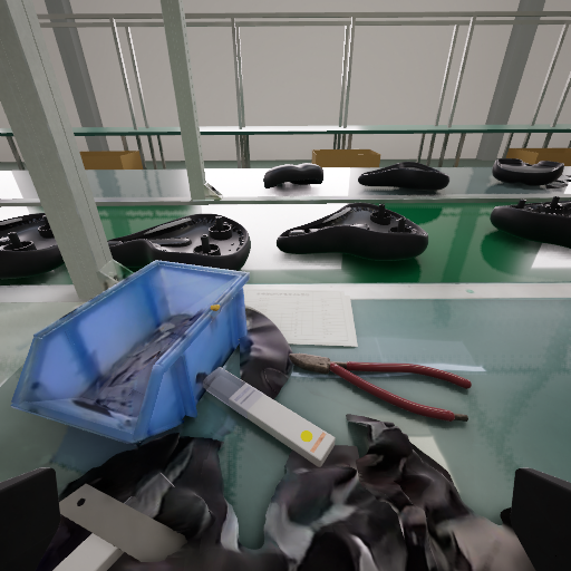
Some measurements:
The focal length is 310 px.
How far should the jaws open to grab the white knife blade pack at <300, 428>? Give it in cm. Probably around 2.2 cm.
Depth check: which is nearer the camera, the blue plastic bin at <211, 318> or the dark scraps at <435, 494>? The dark scraps is closer to the camera.
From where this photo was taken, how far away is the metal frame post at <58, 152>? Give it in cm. That's 32.8 cm.
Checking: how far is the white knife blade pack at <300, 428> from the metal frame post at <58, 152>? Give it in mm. That's roughly 369 mm.
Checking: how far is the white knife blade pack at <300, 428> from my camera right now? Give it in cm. 23.4 cm.
